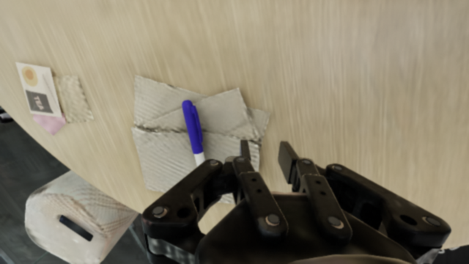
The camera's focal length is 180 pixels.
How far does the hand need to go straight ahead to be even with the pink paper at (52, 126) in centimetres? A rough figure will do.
9 cm
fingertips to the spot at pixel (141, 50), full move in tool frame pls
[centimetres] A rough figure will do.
left by 13 cm, up by 9 cm and forward by 7 cm
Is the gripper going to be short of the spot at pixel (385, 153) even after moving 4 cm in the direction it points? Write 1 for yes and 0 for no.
0
